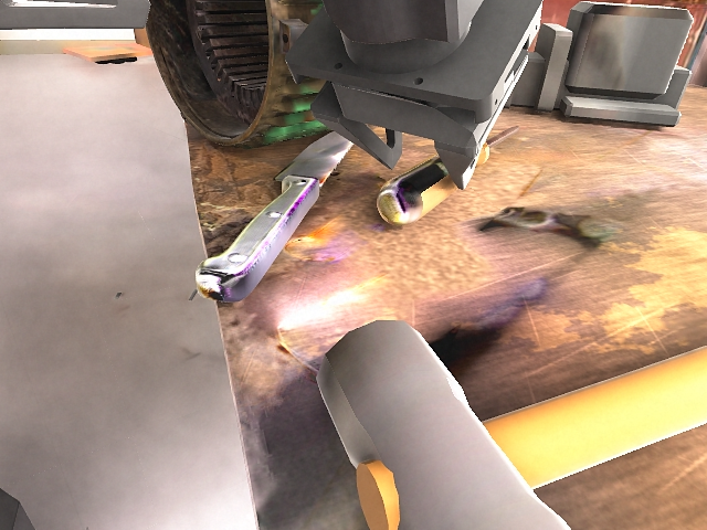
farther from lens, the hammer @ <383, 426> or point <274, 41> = point <274, 41>
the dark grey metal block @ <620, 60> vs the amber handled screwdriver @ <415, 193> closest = amber handled screwdriver
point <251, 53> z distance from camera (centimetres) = 39.5
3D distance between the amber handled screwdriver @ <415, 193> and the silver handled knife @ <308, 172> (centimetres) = 8.9
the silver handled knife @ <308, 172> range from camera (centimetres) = 30.6
